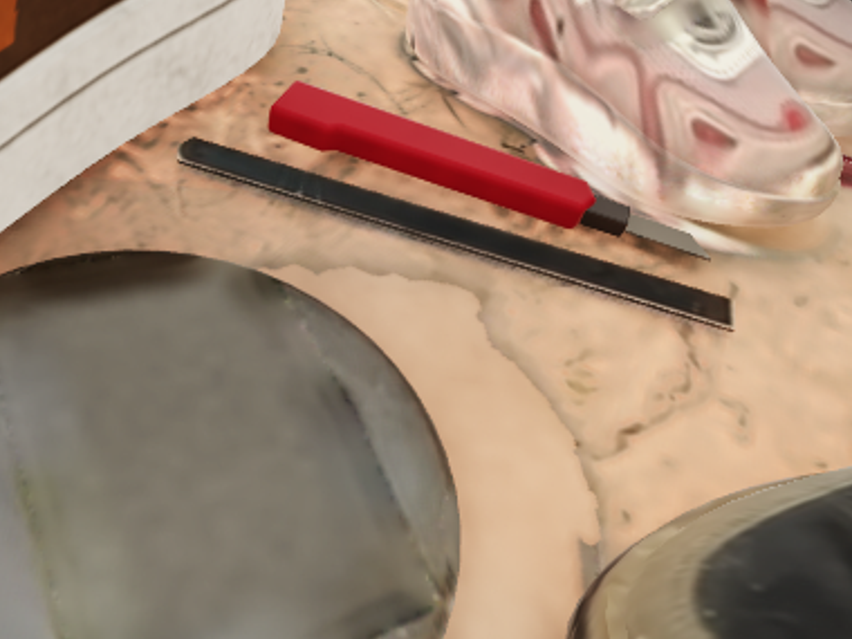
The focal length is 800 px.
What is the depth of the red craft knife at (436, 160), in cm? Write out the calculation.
Physical span ≈ 14.2 cm
Endpoints: (273, 103), (708, 255)
Apparent span = √((708 - 273)² + (255 - 103)²) = 461 px
Distance = focal length · physical span / apparent span = 800 · 14.2 / 461 = 24.6 cm
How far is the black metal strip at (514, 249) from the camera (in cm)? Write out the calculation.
Physical span ≈ 17.4 cm
Endpoints: (177, 148), (735, 316)
Apparent span = √((735 - 177)² + (316 - 148)²) = 583 px
Distance = focal length · physical span / apparent span = 800 · 17.4 / 583 = 23.9 cm
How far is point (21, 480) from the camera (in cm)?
16.2
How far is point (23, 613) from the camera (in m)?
0.147
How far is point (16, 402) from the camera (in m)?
0.173
